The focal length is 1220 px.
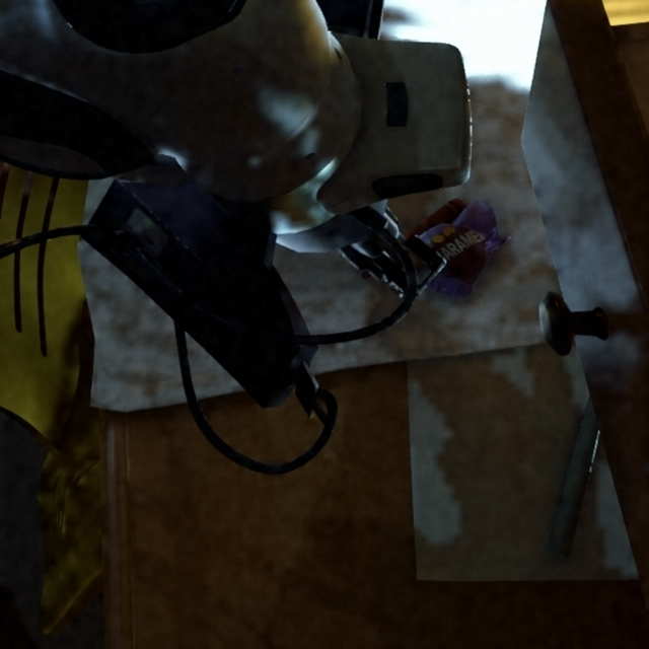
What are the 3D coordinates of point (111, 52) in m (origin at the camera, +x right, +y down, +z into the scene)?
(-0.073, -0.093, 0.417)

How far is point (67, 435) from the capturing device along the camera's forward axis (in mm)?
1036

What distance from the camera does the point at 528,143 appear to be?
0.49 metres

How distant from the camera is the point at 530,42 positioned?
2.808 feet

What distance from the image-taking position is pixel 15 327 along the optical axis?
1.01 m

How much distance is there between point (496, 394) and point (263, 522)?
156mm

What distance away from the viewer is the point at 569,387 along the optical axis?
28.25 inches

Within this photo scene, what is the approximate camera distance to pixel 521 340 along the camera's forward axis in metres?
0.73

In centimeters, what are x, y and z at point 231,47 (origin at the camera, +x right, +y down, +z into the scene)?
(-3.2, -9.6, 42.4)

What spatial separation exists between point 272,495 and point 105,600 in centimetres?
10.7

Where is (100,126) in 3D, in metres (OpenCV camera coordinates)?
(-0.087, -0.077, 0.474)

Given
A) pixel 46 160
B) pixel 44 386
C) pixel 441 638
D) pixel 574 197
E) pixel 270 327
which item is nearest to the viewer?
pixel 574 197

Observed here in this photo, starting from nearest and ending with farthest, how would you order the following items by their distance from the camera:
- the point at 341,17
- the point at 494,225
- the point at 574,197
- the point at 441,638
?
the point at 574,197 < the point at 441,638 < the point at 494,225 < the point at 341,17

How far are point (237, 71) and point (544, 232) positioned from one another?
377mm

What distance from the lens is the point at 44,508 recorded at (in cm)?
101.0

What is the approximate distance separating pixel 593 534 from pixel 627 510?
0.888 feet

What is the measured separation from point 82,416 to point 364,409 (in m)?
0.41

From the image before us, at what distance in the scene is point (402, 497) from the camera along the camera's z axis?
0.69 m

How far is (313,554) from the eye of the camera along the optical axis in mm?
670

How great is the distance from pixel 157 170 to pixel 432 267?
9.66 inches

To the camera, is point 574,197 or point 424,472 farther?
point 424,472

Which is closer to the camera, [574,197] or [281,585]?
[574,197]

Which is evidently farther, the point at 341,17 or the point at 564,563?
the point at 341,17
